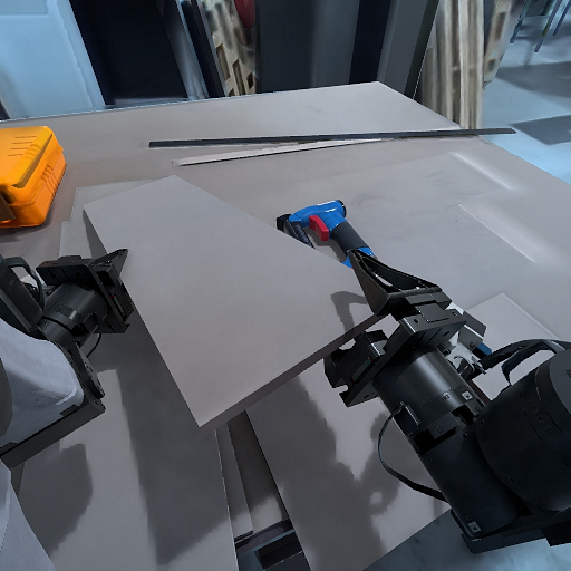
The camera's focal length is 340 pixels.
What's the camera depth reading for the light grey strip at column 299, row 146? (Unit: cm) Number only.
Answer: 92.1
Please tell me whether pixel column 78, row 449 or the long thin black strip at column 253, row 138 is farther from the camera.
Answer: long thin black strip at column 253, row 138
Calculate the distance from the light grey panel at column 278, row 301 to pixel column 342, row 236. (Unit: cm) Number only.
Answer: 32.5
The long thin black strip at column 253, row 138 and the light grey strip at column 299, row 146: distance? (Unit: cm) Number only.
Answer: 13.3
